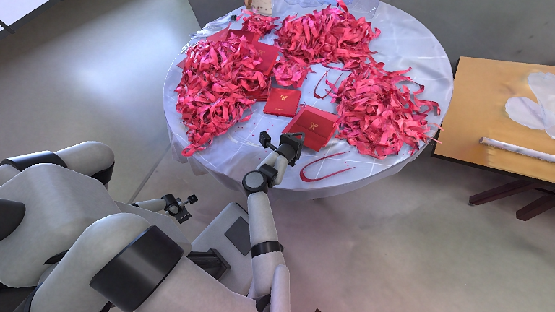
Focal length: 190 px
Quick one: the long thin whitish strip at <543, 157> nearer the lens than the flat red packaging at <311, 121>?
No
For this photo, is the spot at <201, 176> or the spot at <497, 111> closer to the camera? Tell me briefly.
The closer one is the spot at <497, 111>.
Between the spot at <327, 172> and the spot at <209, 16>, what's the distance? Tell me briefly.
182.7cm
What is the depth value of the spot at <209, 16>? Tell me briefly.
About 169.6cm.
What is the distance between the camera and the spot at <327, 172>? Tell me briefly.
Roughly 68.5cm.
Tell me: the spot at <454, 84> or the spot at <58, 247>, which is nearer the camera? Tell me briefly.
Going with the spot at <58, 247>.
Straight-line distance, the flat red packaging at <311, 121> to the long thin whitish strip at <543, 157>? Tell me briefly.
My estimate is 115.6cm.
